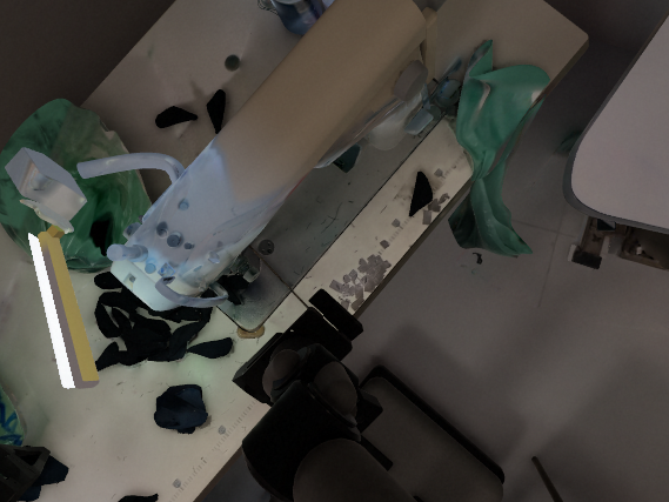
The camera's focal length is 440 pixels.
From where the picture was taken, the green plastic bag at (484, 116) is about 23.8 in away.
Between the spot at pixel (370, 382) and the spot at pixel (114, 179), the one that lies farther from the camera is the spot at pixel (370, 382).
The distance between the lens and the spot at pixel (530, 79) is 23.9 in.
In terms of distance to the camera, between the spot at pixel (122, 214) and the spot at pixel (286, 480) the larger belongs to the spot at pixel (122, 214).
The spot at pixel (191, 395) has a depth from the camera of 27.5 in.
